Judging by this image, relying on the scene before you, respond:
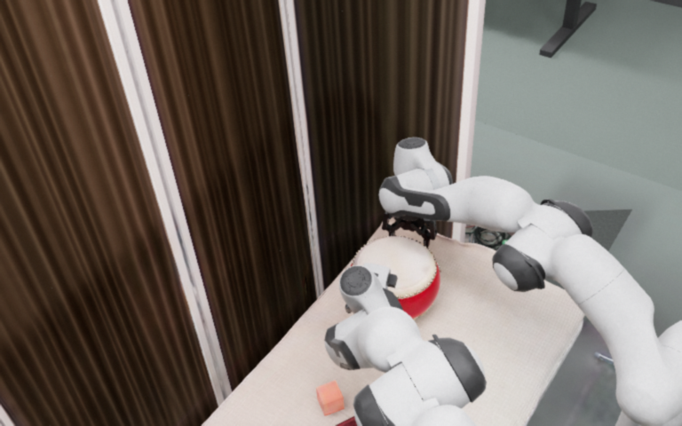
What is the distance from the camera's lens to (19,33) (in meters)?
1.241

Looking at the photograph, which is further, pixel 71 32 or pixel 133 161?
pixel 133 161

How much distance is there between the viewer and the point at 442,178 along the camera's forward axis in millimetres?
1749

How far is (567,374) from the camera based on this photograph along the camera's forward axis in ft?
8.315

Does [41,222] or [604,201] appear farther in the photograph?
[604,201]

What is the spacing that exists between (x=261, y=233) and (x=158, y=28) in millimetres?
755

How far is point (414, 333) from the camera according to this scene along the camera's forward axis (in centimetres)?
120.6

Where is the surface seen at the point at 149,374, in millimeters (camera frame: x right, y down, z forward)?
(-496, 420, 1900)

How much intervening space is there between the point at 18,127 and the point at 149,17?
0.337 metres

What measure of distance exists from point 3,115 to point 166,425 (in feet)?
3.591

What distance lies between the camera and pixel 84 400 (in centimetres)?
173.9

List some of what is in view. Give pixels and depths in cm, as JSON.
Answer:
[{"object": "orange red block", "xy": [325, 397], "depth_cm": 168.2}]

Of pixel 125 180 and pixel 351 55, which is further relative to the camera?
pixel 351 55

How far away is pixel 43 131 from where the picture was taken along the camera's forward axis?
1355mm

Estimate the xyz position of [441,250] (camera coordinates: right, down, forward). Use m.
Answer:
(0.285, 0.107, 2.071)

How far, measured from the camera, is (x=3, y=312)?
4.745 ft

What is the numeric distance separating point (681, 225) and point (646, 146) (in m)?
0.531

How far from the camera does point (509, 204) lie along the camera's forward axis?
144.8 cm
